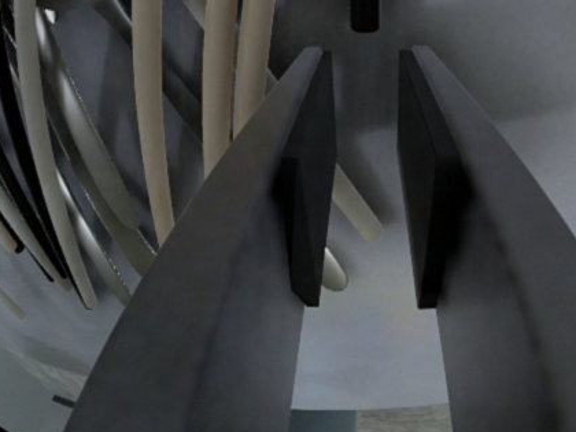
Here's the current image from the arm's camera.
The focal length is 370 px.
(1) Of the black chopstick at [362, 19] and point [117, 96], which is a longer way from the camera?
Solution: point [117, 96]
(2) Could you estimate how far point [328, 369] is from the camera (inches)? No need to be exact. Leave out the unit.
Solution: 8
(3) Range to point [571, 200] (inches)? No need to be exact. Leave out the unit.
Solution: 4
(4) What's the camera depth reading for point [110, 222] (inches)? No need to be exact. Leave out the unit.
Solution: 5
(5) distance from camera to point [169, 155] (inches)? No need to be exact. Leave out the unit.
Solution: 5
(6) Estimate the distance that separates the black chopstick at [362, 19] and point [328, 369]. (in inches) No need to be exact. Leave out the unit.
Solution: 7
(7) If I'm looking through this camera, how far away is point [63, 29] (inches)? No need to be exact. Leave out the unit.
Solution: 4
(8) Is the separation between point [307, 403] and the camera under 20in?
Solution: yes
